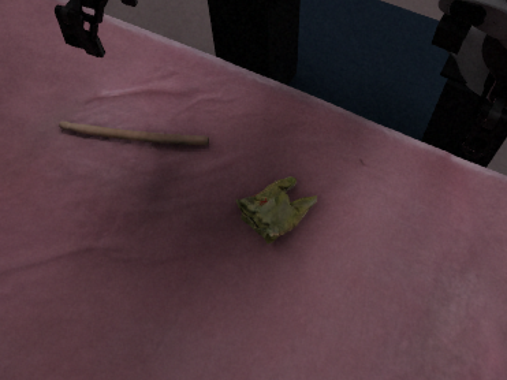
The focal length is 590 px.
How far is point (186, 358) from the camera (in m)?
0.799
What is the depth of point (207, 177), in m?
0.932
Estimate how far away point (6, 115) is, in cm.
97.2
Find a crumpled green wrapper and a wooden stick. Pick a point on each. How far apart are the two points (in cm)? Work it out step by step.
Crumpled green wrapper: at (267, 205), depth ≈ 87.8 cm
Wooden stick: at (193, 138), depth ≈ 94.8 cm
Difference in the image plane ≈ 15.7 cm
Depth difference = 94.8 - 87.8 = 7.0 cm
Distance = √(difference in the image plane² + depth difference²) = √(15.7² + 7.0²) = 17.2 cm
